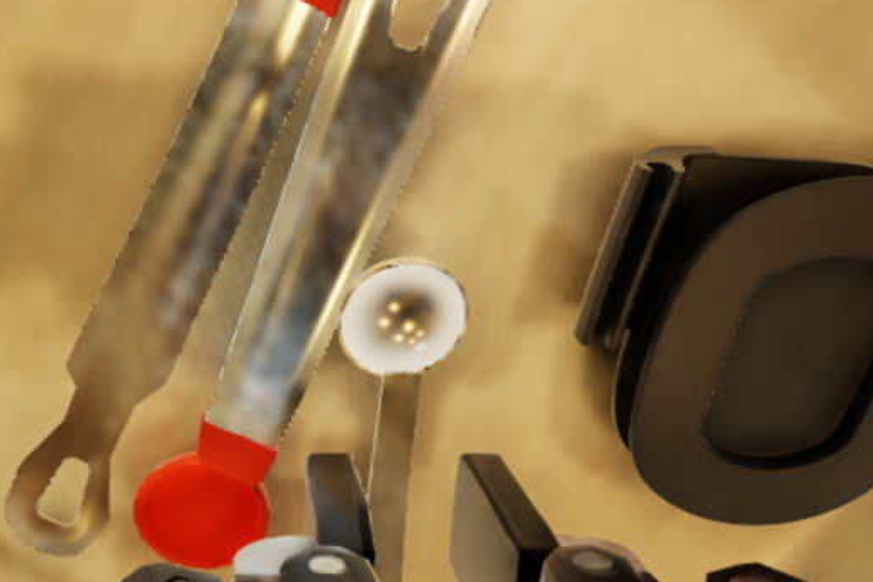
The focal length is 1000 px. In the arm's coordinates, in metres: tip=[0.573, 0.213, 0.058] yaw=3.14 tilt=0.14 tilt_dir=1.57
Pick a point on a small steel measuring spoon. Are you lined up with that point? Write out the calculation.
Small steel measuring spoon: pixel (421, 297)
Going straight down, the gripper lands at: (391, 467)
Gap right in the picture ≈ 0.003 m
Gap up in the picture ≈ 0.031 m
Picture right, in the arm's axes = (cos(yaw), sin(yaw)) = (cos(3.14), sin(3.14)) = (-1.000, 0.002)
Picture up, in the arm's axes = (-sin(yaw), cos(yaw)) = (-0.002, -1.000)
Move = gap right × picture right + gap up × picture up = 0.003 × (-1.000, 0.002) + 0.031 × (-0.002, -1.000) = (-0.003, -0.031) m
Target = tip + move = (0.573, 0.213) + (-0.003, -0.031) = (0.570, 0.182) m
Length of the move = √((-0.003)² + (-0.031)²) = 0.031 m
Lined up (within 0.02 m)? 0.031 ≥ 0.02, so no
